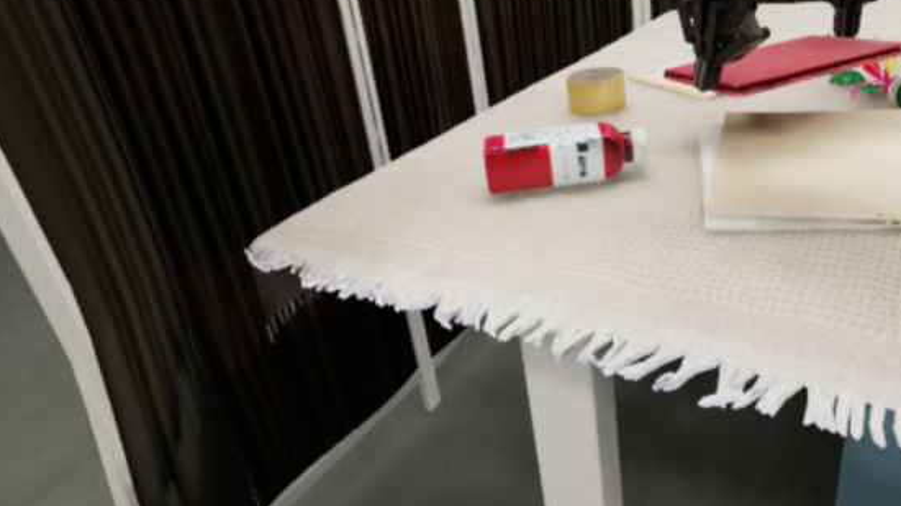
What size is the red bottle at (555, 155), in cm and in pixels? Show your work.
True size ≈ 16.9 cm
Opposite edges: (485, 165), (632, 146)
Apparent size = sqrt((632 - 485)^2 + (165 - 146)^2) = 148 px
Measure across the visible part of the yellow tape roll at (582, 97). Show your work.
True size ≈ 8.7 cm
Opposite edges: (566, 94), (625, 89)
Apparent size = sqrt((625 - 566)^2 + (94 - 89)^2) = 59 px
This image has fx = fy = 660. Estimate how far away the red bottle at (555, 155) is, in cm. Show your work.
Depth = focal length * true size / apparent size = 660 * 16.9 / 148 = 75.4 cm
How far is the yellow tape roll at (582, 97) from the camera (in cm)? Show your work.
Depth = focal length * true size / apparent size = 660 * 8.7 / 59 = 97.3 cm
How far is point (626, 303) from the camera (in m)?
0.540
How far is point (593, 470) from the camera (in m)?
0.705
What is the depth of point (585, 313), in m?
0.540
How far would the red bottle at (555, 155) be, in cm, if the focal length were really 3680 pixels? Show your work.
Depth = focal length * true size / apparent size = 3680 * 16.9 / 148 = 420.2 cm
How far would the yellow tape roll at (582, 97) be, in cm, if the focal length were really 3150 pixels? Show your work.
Depth = focal length * true size / apparent size = 3150 * 8.7 / 59 = 464.5 cm
